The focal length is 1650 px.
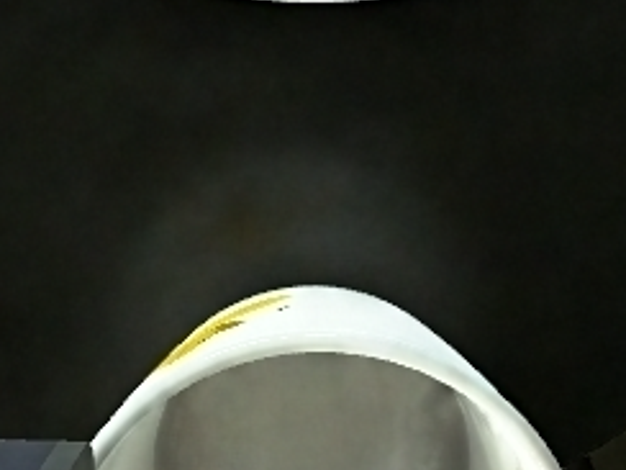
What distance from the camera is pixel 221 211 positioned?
35.9 centimetres

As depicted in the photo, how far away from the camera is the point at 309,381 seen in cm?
35.8

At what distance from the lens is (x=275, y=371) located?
358 millimetres

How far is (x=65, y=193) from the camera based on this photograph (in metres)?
0.358

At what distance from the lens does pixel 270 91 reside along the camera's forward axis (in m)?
0.355

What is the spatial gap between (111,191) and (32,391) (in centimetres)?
4.8

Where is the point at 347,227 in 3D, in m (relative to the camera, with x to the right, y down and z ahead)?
(0.008, -0.002, 0.361)

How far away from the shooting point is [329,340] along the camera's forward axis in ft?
0.894

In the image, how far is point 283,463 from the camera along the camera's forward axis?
361mm

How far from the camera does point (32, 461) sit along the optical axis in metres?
0.126

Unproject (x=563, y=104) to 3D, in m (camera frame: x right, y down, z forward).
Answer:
(0.054, -0.028, 0.357)

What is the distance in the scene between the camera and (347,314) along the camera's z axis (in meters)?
0.299

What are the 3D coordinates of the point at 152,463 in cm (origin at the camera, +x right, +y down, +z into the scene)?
(-3.4, 4.9, 35.6)
